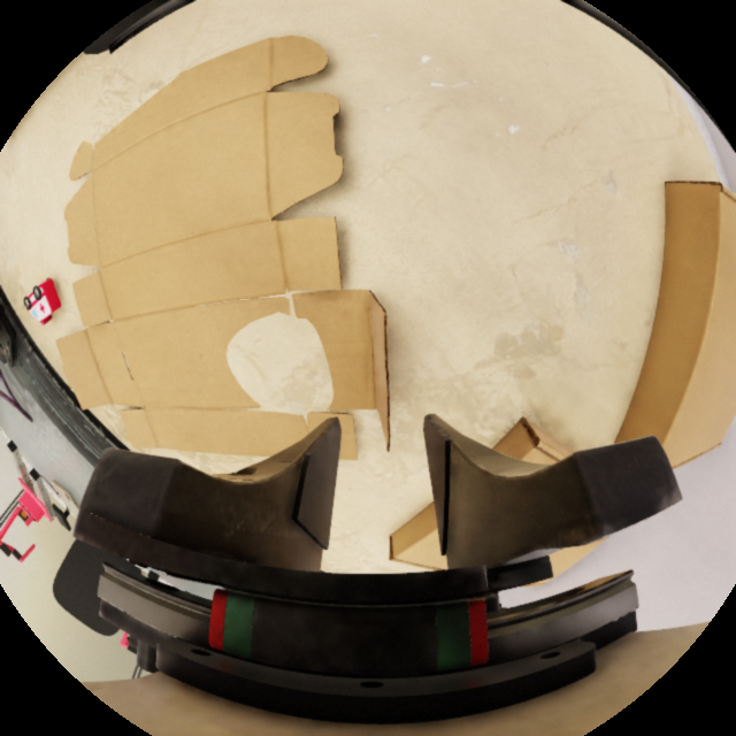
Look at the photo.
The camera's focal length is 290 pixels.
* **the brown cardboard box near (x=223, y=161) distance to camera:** 13.8 centimetres
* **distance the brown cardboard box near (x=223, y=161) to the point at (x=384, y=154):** 10.1 centimetres
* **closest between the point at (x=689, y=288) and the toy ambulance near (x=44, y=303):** the point at (x=689, y=288)
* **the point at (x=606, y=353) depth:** 19.0 centimetres
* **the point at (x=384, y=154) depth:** 14.2 centimetres
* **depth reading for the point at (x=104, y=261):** 16.6 centimetres
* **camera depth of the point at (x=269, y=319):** 19.2 centimetres
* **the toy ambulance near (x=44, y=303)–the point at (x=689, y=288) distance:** 59.0 centimetres
